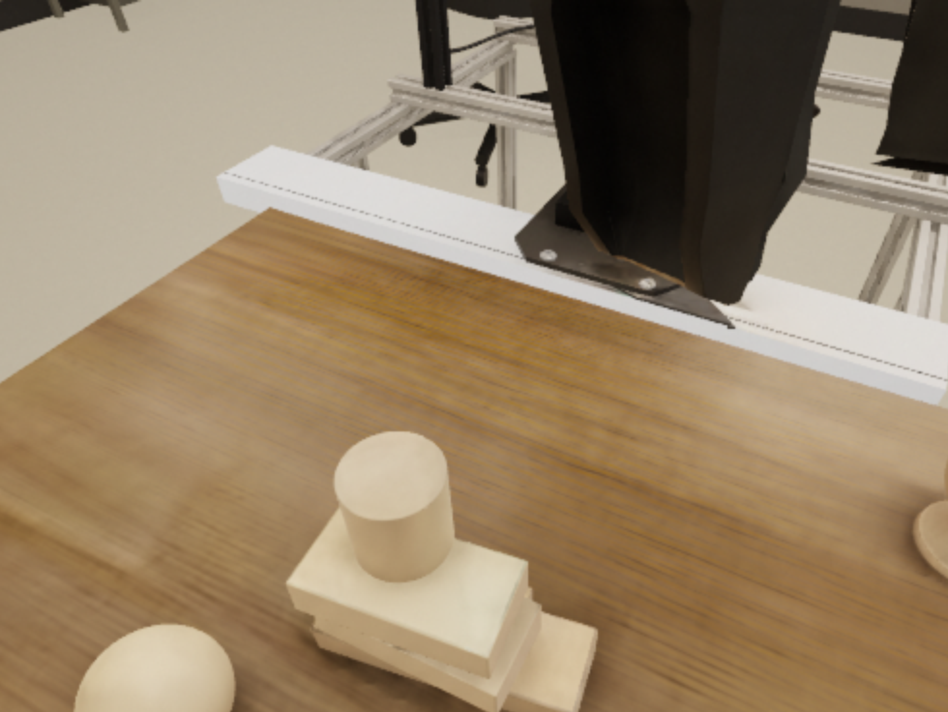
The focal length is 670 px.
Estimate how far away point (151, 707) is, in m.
0.182
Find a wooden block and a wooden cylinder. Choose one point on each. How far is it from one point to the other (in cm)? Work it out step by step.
Wooden block: at (474, 604), depth ~ 18.1 cm
Wooden cylinder: at (411, 536), depth ~ 17.1 cm
Difference across the image ~ 2.5 cm
Depth difference = 18.1 - 17.1 = 1.0 cm
Total distance = sqrt(difference across the image**2 + depth difference**2) = sqrt(2.5**2 + 1.0**2) = 2.7 cm
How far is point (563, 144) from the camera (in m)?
0.070
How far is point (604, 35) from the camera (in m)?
0.066
